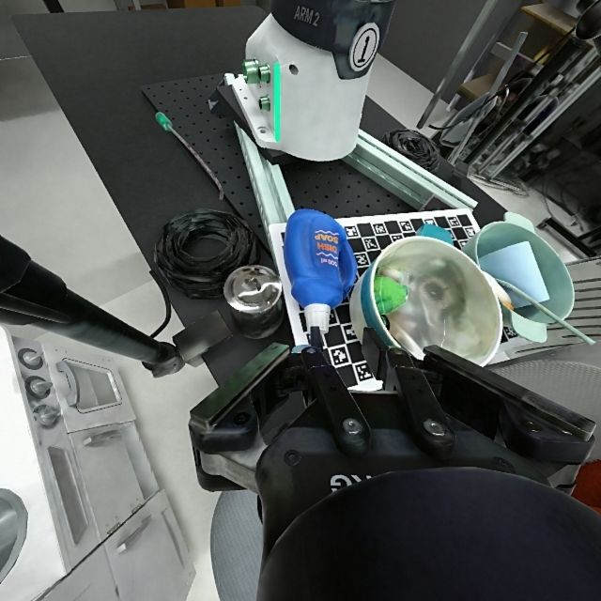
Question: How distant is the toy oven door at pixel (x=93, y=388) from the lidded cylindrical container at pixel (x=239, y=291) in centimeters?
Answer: 80.9 cm

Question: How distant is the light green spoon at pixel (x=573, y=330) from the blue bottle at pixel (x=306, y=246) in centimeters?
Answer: 25.2 cm

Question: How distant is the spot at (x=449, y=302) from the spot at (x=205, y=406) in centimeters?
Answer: 26.3 cm

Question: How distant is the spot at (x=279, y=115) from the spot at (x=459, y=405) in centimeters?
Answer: 34.7 cm

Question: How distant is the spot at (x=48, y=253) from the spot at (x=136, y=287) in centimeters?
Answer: 45.4 cm

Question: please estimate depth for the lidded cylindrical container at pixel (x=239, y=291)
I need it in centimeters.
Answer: 20.9 cm

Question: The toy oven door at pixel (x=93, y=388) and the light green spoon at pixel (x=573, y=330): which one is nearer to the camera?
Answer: the light green spoon

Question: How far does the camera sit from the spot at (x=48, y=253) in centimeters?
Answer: 104.6 cm

